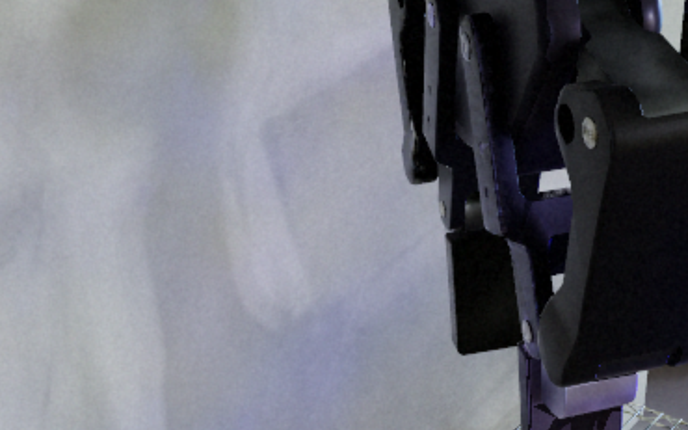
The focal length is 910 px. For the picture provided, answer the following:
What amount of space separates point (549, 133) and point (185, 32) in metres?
0.69

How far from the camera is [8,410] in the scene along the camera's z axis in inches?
30.10

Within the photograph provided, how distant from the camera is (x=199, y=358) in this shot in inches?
36.37

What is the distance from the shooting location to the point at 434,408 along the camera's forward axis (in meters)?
1.30

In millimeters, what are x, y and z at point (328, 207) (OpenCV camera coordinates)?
(-18, -8, 1025)

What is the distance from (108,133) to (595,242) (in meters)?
0.69

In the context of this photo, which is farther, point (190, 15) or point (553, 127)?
point (190, 15)

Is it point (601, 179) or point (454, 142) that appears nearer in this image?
point (601, 179)

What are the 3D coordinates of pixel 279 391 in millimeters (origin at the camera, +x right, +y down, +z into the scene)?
(-73, 203, 1031)

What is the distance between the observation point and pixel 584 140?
0.14 meters

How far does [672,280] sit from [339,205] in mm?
894

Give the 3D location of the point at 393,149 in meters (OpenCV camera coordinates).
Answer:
(0.059, -0.077, 1.092)

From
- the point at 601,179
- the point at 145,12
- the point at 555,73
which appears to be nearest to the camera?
the point at 601,179

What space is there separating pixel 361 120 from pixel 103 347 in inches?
15.41

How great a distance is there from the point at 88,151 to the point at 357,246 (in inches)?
15.62

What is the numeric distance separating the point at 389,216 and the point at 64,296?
45.1cm

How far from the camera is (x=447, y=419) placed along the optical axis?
4.380 feet

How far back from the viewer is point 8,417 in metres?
0.77

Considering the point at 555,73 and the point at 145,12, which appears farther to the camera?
the point at 145,12

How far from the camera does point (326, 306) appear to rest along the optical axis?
41.77 inches

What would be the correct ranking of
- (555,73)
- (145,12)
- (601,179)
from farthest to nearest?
(145,12) > (555,73) > (601,179)

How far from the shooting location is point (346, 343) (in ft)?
3.63

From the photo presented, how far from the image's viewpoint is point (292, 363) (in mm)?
1038
